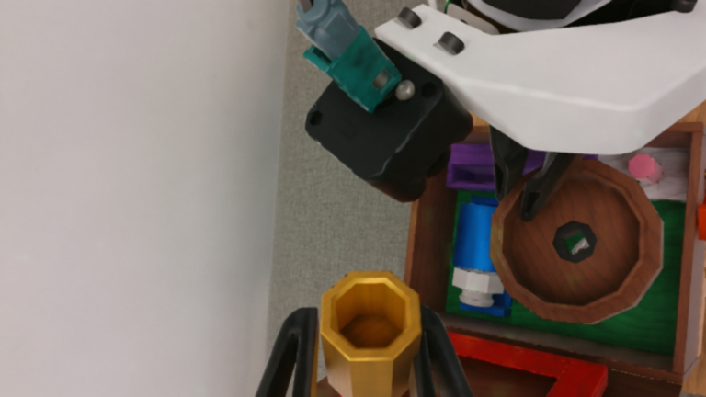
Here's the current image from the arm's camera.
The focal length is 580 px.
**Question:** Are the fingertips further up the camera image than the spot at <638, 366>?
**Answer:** yes

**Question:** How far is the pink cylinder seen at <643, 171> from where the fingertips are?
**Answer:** approx. 20.4cm

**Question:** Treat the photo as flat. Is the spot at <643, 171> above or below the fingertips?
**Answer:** above

